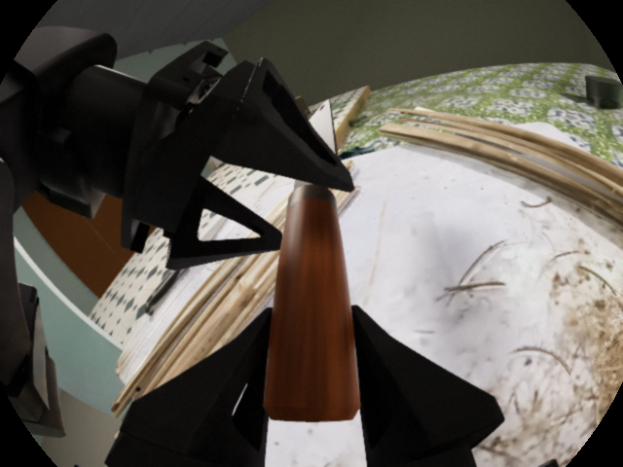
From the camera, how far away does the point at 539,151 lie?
174mm

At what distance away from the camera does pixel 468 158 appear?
278 mm

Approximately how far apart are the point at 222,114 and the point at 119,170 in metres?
0.053

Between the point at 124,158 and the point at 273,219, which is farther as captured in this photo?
the point at 273,219

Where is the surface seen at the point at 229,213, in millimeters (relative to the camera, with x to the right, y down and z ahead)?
(-56, -14, 156)

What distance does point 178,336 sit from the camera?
0.847 feet

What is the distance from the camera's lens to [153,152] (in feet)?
0.204

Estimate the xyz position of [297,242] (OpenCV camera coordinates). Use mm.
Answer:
(-6, 4, 109)

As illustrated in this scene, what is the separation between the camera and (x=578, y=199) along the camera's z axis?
0.135 meters

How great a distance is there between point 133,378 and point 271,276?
0.784 feet

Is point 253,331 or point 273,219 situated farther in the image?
point 273,219

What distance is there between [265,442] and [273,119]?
0.118m

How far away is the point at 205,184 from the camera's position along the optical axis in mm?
150

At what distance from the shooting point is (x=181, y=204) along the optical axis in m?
0.082

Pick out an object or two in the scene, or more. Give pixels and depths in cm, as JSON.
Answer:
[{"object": "broad knife", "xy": [299, 393], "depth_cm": 6.2}, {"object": "thin strip", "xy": [175, 345], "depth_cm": 24.6}, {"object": "long wooden strip", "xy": [225, 309], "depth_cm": 25.7}, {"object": "brown slat", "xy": [445, 136], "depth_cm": 31.6}]

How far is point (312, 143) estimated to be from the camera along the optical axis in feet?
0.372

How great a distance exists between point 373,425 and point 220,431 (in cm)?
5.9
